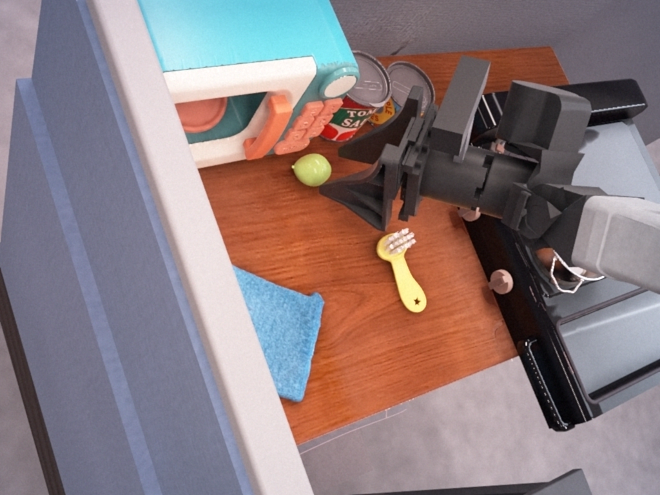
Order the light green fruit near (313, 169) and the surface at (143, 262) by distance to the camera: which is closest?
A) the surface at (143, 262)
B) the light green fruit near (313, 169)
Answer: A)
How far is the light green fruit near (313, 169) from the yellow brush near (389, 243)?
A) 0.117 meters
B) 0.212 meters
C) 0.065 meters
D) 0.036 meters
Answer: A)
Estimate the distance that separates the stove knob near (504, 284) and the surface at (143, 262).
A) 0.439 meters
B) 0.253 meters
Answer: A)
